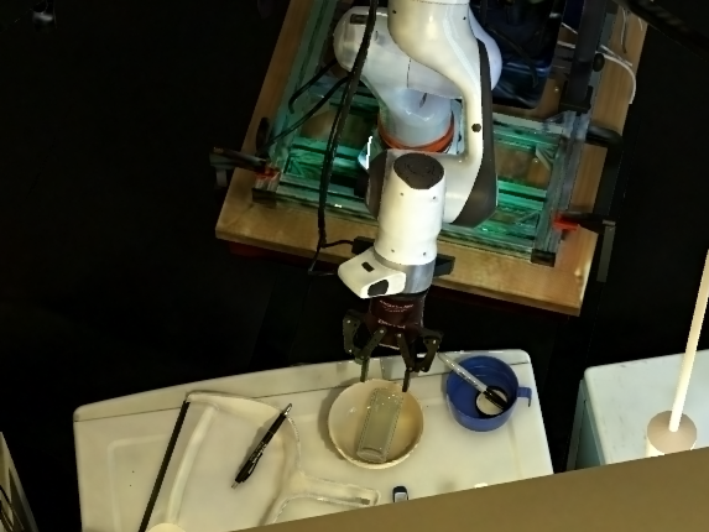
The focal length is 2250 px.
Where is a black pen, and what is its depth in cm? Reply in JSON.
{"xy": [241, 474], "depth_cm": 323.1}
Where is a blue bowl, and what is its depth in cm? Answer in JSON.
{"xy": [491, 373], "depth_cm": 333.4}
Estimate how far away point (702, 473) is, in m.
1.645
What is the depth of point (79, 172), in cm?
472.6
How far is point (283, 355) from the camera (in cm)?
441.1
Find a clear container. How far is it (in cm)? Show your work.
Pixel: (371, 448)
Edge pixels: (370, 461), (390, 388)
Size in the image = sqrt((390 - 370)**2 + (461 - 388)**2) = 76 px
Real size ~ 10.9 cm
Depth = focal length * real size / size in the image = 2250 * 10.9 / 76 = 322.7 cm
